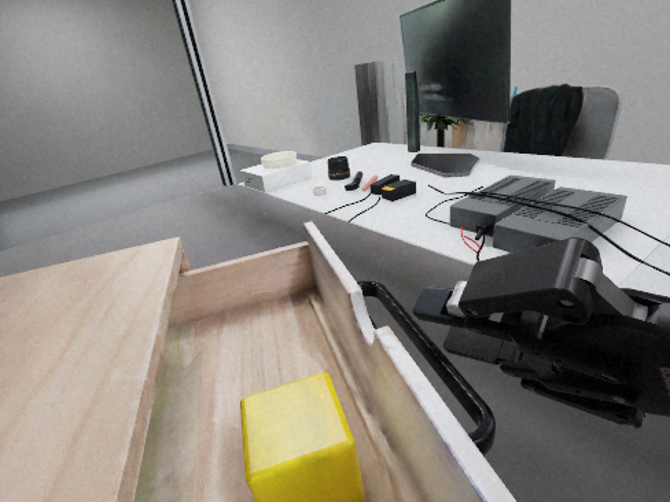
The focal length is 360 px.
1. Work out how far the yellow block located at <298, 420> is from the white case located at <269, 172>. Answer in a sentence.
The straight-line distance between the yellow block located at <298, 420> and the white case located at <269, 172> is 111.0 centimeters.
2. How far is the spot at pixel <411, 259> from me, looking through this camera? Answer in a sentence.
As far as I can tell, the spot at pixel <411, 259> is 66.1 centimeters from the camera.
3. How far is the white case located at <269, 172> from where the picture was taken? Answer in a sentence.
Seen from the camera, the white case located at <269, 172> lies at a depth of 121.1 centimeters.
4. Relative to the yellow block located at <298, 420>, how far back does the spot at pixel <551, 130> sit? Answer in a sentence.
The additional distance from the camera to the spot at pixel <551, 130>, beyond the yellow block located at <298, 420>, is 141.7 centimeters.
5. Depth reading at the spot at pixel <479, 264>? Answer in a sentence.
The spot at pixel <479, 264> has a depth from the camera of 18.5 centimeters.
6. Which is farther from the spot the photo was taken from, the spot at pixel <574, 379> or the spot at pixel <85, 406>? Answer in a sentence.
Between the spot at pixel <574, 379> and the spot at pixel <85, 406>, the greater distance from the camera belongs to the spot at pixel <574, 379>.
